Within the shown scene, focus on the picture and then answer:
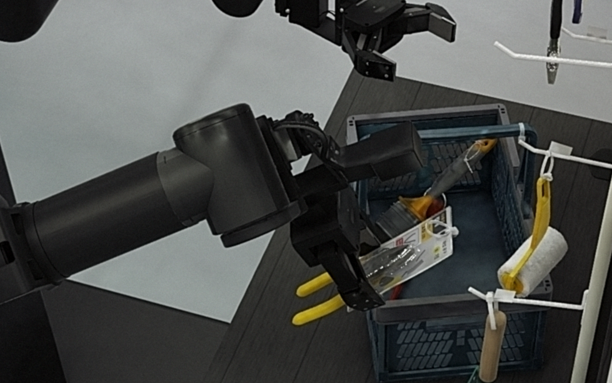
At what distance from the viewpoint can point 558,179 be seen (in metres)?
1.86

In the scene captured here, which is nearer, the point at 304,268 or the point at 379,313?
the point at 379,313

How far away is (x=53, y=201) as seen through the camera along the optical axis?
1252mm

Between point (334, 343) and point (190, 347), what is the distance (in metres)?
0.83

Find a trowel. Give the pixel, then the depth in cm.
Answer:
(488, 367), 131.3 cm

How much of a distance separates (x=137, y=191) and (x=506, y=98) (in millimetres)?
2052

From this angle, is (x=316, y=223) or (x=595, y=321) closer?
(x=595, y=321)

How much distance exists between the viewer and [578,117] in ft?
6.34

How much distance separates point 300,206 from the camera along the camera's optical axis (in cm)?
128.6

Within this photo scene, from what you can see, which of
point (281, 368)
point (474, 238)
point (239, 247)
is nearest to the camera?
point (281, 368)

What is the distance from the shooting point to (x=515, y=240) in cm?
170.0

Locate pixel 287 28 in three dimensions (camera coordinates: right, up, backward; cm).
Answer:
(-4.3, 38.8, -336.0)

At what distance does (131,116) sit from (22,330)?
104.9 cm

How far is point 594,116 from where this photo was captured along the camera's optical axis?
3130 millimetres

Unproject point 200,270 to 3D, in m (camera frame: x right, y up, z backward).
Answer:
(-0.215, -0.160, -2.873)

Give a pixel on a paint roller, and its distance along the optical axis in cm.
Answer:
[533, 268], 145.0 cm

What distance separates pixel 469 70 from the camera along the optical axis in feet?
10.64

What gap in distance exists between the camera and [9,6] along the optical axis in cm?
154.1

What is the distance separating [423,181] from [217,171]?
0.65 metres
